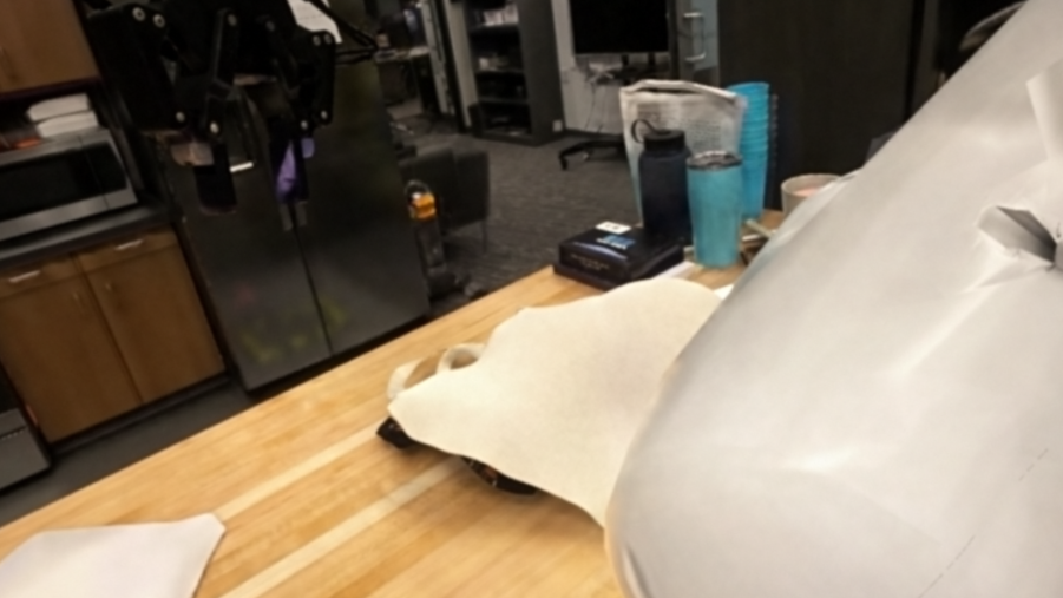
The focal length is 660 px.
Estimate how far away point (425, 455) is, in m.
0.768
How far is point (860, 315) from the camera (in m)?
0.138
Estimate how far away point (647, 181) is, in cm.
112.4
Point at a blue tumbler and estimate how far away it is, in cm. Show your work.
Location: (712, 198)
Edge pixels: (690, 212), (740, 212)
Size in pixels = 740 - 690 = 50 px
True size ≈ 7.9 cm
Distance = focal length * true size / size in pixels = 660 * 7.9 / 50 = 104.3 cm
